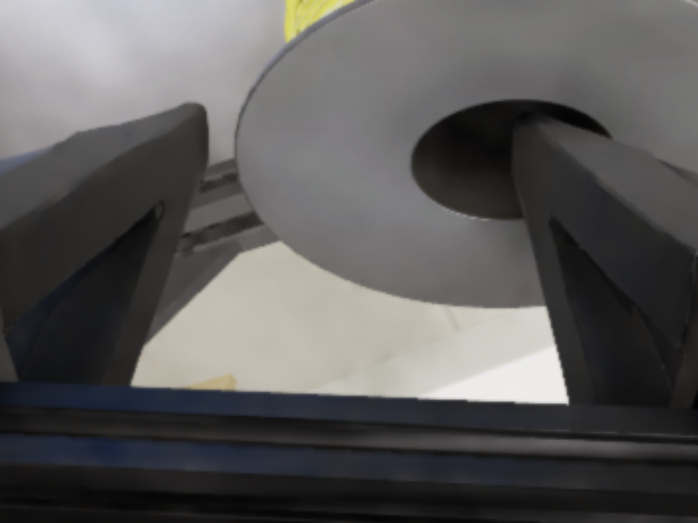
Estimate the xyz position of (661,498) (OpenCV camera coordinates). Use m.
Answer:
(0.027, 0.021, 0.084)

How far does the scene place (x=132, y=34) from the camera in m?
0.249

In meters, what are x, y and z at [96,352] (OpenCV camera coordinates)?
(-0.034, 0.012, 0.130)

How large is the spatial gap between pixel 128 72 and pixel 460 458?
19.6 cm

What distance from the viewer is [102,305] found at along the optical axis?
135 millimetres

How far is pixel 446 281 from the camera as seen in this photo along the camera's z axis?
172 millimetres

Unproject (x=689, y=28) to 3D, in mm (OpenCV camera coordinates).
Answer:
(49, -34, 138)

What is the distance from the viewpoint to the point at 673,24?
13.8cm

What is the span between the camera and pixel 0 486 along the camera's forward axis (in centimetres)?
9.2

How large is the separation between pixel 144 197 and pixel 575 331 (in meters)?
0.064

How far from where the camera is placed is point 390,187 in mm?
158

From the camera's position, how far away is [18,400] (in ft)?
0.298

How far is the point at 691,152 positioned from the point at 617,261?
49 mm

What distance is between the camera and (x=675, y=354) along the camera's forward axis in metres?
0.132

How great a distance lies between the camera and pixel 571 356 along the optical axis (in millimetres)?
135
